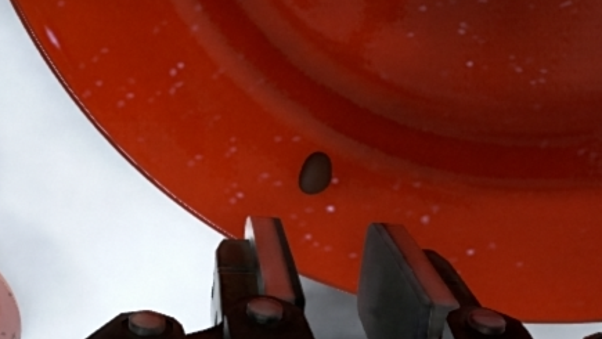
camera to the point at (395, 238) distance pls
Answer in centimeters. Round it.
16cm or so.
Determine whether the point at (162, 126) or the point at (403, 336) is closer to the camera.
The point at (403, 336), it seems.
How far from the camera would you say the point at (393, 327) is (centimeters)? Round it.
Depth: 15cm.
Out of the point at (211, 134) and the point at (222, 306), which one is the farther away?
The point at (211, 134) is further.
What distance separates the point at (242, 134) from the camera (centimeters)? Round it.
About 20cm from the camera.
